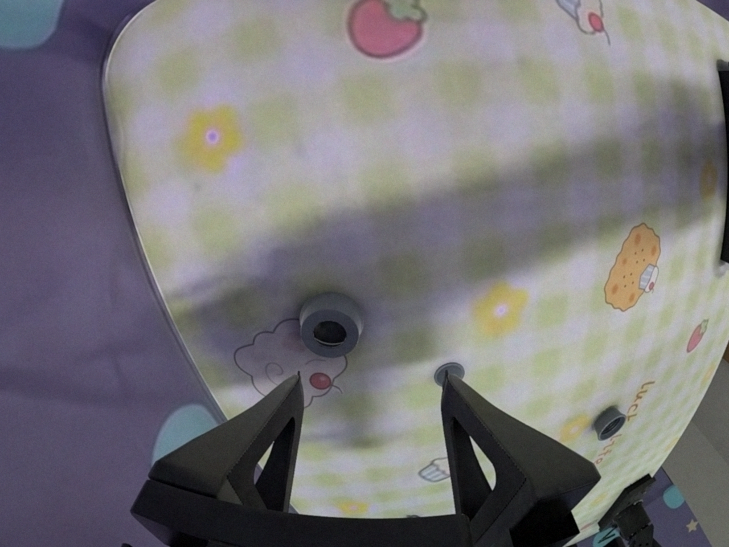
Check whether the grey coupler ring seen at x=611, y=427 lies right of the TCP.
yes
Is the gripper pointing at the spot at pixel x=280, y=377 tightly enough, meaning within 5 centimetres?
no
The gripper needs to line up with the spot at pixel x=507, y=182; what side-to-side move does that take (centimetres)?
7.1 centimetres to the right
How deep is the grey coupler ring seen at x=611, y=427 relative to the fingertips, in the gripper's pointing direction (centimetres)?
5.0 centimetres
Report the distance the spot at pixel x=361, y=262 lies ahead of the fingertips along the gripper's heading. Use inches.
2.2 inches
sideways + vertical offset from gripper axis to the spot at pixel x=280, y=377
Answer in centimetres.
5.7 centimetres to the left, 4.3 centimetres down
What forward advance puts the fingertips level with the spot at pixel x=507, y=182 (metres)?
0.056 metres
